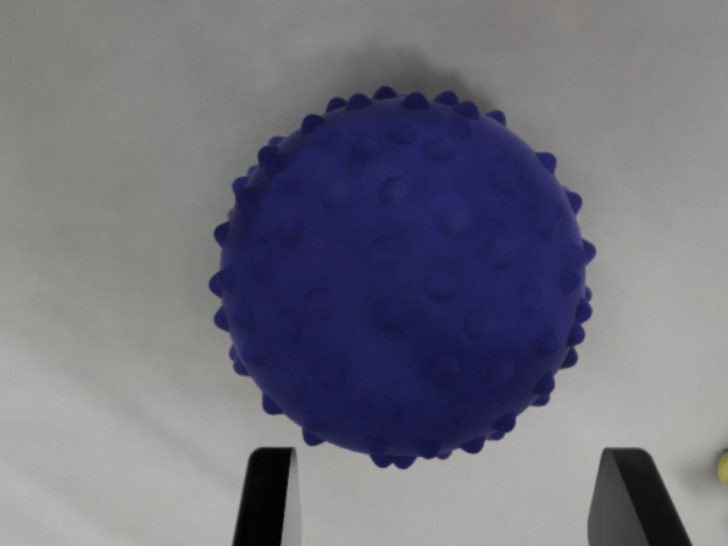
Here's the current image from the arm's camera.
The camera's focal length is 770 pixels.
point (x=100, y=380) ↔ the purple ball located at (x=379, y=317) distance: 5.7 inches.
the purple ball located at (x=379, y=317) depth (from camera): 5.4 inches.
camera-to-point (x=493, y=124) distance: 6.3 inches.
